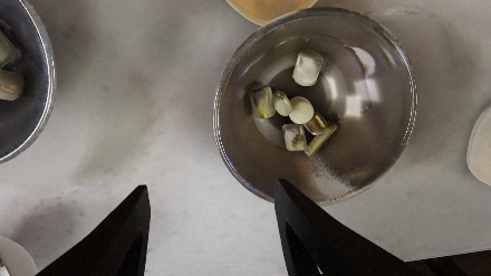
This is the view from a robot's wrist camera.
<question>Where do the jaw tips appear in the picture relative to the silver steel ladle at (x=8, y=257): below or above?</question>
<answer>above</answer>
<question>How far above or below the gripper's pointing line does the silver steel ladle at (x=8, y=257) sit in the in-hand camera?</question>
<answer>down: 12.8 centimeters</answer>
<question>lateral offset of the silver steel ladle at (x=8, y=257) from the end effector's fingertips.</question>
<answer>left: 15.5 centimeters</answer>
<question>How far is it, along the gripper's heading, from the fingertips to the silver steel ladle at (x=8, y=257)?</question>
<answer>roughly 7.5 centimeters</answer>
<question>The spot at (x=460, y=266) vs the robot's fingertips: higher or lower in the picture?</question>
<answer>lower</answer>
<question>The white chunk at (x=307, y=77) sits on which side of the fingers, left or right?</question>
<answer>right</answer>
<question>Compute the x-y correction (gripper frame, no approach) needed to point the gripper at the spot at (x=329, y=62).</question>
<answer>right: 10.2 centimeters / up: 0.1 centimeters</answer>
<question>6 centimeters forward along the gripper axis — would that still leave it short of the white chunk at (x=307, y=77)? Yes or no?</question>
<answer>yes</answer>
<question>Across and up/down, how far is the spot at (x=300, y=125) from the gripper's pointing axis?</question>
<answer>right: 7.8 centimeters / down: 4.9 centimeters</answer>
